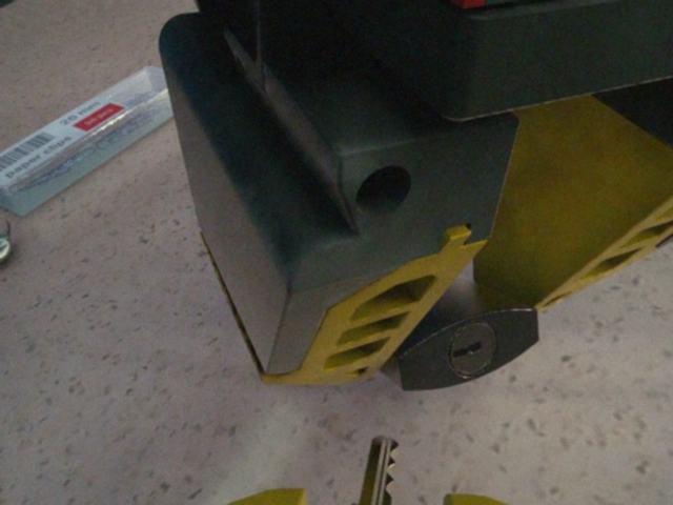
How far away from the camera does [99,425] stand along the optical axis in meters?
0.20

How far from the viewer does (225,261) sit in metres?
0.10

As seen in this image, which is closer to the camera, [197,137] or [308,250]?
[308,250]

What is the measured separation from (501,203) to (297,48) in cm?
7.3

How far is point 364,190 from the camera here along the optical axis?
0.06m

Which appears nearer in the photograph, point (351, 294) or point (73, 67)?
point (351, 294)

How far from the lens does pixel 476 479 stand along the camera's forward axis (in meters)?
0.16

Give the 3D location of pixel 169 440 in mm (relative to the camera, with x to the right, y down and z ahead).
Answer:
(-51, 58, 188)

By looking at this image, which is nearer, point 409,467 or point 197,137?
point 197,137

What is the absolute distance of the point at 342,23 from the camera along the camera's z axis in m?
0.06

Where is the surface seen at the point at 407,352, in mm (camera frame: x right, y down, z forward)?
(13, 18, 111)

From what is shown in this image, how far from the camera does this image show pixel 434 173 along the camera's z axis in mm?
60

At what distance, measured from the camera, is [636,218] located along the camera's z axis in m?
0.10

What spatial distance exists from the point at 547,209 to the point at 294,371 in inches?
2.27

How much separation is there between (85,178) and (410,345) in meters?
0.25

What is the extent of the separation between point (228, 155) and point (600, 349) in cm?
15.1

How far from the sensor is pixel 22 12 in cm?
54.0
